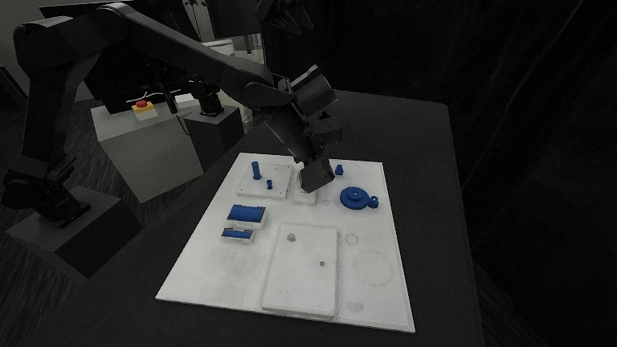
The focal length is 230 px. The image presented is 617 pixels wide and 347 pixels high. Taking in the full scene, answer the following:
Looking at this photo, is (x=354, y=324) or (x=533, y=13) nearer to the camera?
(x=354, y=324)

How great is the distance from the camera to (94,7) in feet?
3.54

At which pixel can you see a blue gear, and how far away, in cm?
[361,197], 49.4 cm

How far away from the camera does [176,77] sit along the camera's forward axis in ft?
4.66

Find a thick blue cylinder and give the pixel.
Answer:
(245, 213)

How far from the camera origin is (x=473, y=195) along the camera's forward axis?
1.19 metres

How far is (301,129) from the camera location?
0.42 m

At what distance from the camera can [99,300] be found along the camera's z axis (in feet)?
1.19

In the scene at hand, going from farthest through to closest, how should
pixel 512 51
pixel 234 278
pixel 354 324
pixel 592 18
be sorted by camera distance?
pixel 512 51 > pixel 592 18 > pixel 234 278 > pixel 354 324

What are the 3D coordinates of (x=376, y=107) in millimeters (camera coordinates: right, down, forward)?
(255, -249, 882)

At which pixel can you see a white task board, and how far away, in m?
(341, 256), 0.409 m

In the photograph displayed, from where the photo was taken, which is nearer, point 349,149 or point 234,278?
point 234,278

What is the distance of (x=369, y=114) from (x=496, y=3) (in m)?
0.76

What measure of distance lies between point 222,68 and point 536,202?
3.803ft

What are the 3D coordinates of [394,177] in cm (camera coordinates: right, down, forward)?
(21.2, 1.1, 57.6)

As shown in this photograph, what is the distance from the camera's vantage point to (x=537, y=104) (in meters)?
0.87

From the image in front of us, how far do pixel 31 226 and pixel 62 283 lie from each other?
998mm

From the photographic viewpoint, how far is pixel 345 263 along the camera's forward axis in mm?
399

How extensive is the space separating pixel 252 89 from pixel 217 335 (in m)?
0.35

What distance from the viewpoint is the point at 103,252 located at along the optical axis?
0.51 m
